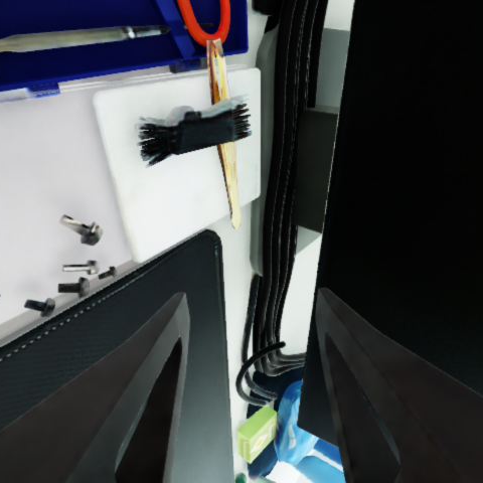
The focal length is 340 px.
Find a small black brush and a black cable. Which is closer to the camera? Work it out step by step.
Small black brush: pixel (175, 131), depth ≈ 11.3 cm
Black cable: pixel (254, 276), depth ≈ 22.4 cm
Depths: 11.3 < 22.4
Answer: small black brush
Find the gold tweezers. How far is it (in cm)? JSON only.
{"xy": [227, 166], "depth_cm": 15.1}
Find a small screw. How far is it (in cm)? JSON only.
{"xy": [91, 231], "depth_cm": 11.1}
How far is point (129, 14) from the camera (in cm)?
10.5
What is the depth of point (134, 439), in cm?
9.1
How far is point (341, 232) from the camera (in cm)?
12.3
